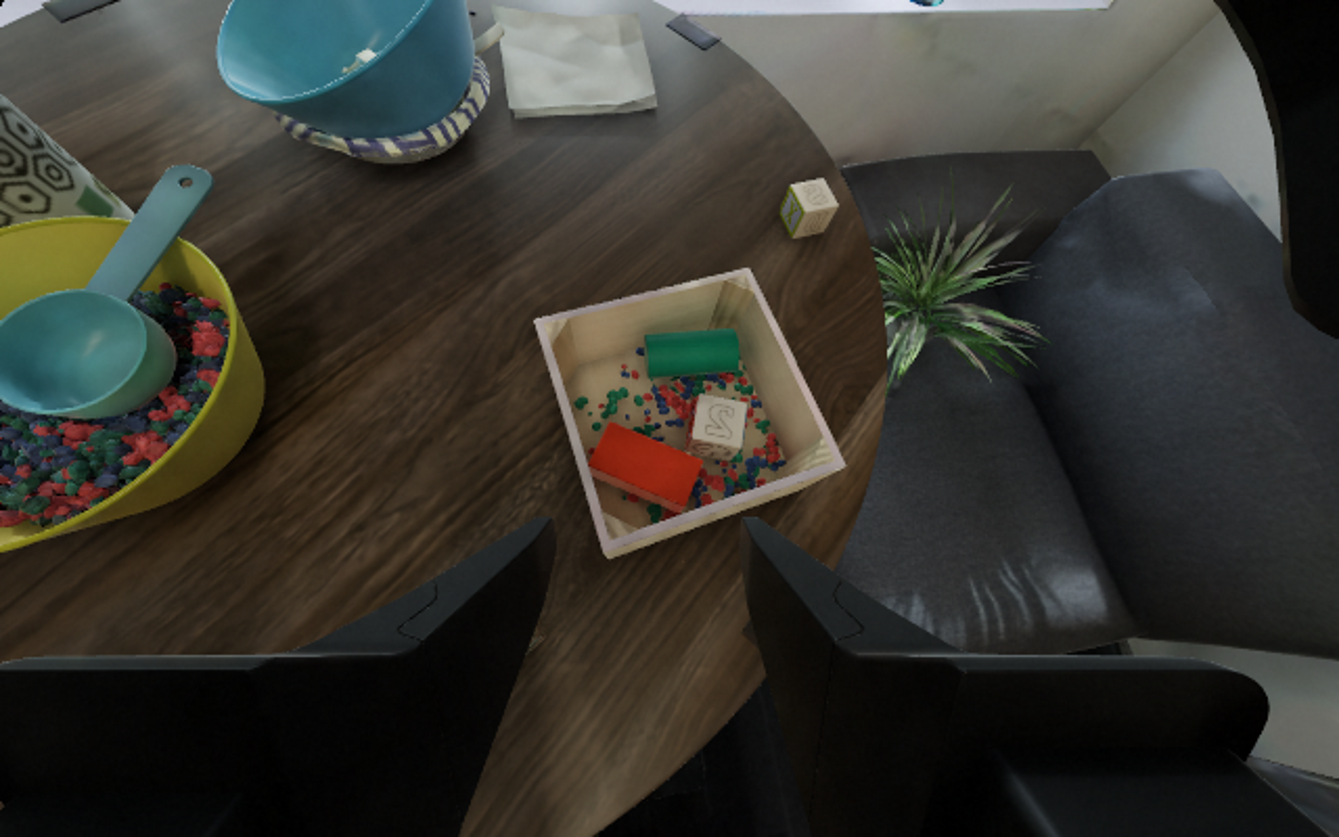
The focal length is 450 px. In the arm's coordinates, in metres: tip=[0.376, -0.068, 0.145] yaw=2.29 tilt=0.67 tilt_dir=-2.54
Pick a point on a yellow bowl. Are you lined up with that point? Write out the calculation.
Yellow bowl: pixel (203, 436)
Going straight down, the gripper lands at: (634, 562)
Offset right in the picture ≈ -0.211 m
Offset up in the picture ≈ 0.055 m
Picture right, in the arm's axes = (cos(yaw), sin(yaw)) = (cos(2.29), sin(2.29)) = (-0.659, 0.752)
Picture up, in the arm's axes = (-sin(yaw), cos(yaw)) = (-0.752, -0.659)
Move = offset right × picture right + offset up × picture up = -0.211 × (-0.659, 0.752) + 0.055 × (-0.752, -0.659) = (0.098, -0.195) m
Goal = tip + move = (0.376, -0.068) + (0.098, -0.195) = (0.474, -0.263) m
Length of the move = √(0.098² + (-0.195)²) = 0.218 m
Lined up (within 0.02 m)? 0.218 ≥ 0.02, so no
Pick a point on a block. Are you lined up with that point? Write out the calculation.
Block: pixel (729, 421)
Going straight down, the gripper lands at: (634, 562)
Offset right in the picture ≈ 0.054 m
Offset up in the picture ≈ 0.078 m
Picture right, in the arm's axes = (cos(yaw), sin(yaw)) = (cos(2.29), sin(2.29)) = (-0.659, 0.752)
Picture up, in the arm's axes = (-sin(yaw), cos(yaw)) = (-0.752, -0.659)
Move = offset right × picture right + offset up × picture up = 0.054 × (-0.659, 0.752) + 0.078 × (-0.752, -0.659) = (-0.094, -0.011) m
Goal = tip + move = (0.376, -0.068) + (-0.094, -0.011) = (0.282, -0.079) m
Length of the move = √((-0.094)² + (-0.011)²) = 0.095 m
Lined up (within 0.02 m)? 0.095 ≥ 0.02, so no
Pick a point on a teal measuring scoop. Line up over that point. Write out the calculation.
Teal measuring scoop: pixel (51, 346)
Going straight down, the gripper lands at: (634, 562)
Offset right in the picture ≈ -0.301 m
Offset up in the picture ≈ 0.103 m
Picture right, in the arm's axes = (cos(yaw), sin(yaw)) = (cos(2.29), sin(2.29)) = (-0.659, 0.752)
Picture up, in the arm's axes = (-sin(yaw), cos(yaw)) = (-0.752, -0.659)
Move = offset right × picture right + offset up × picture up = -0.301 × (-0.659, 0.752) + 0.103 × (-0.752, -0.659) = (0.121, -0.294) m
Goal = tip + move = (0.376, -0.068) + (0.121, -0.294) = (0.497, -0.362) m
Length of the move = √(0.121² + (-0.294)²) = 0.318 m
Lined up to begin with (within 0.02 m)? 0.318 ≥ 0.02, so no
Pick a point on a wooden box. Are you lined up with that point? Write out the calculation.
Wooden box: pixel (603, 327)
Going straight down, the gripper lands at: (634, 562)
Offset right in the picture ≈ -0.023 m
Offset up in the picture ≈ 0.133 m
Picture right, in the arm's axes = (cos(yaw), sin(yaw)) = (cos(2.29), sin(2.29)) = (-0.659, 0.752)
Picture up, in the arm's axes = (-sin(yaw), cos(yaw)) = (-0.752, -0.659)
Move = offset right × picture right + offset up × picture up = -0.023 × (-0.659, 0.752) + 0.133 × (-0.752, -0.659) = (-0.085, -0.105) m
Goal = tip + move = (0.376, -0.068) + (-0.085, -0.105) = (0.291, -0.173) m
Length of the move = √((-0.085)² + (-0.105)²) = 0.135 m
Lined up (within 0.02 m)? 0.135 ≥ 0.02, so no
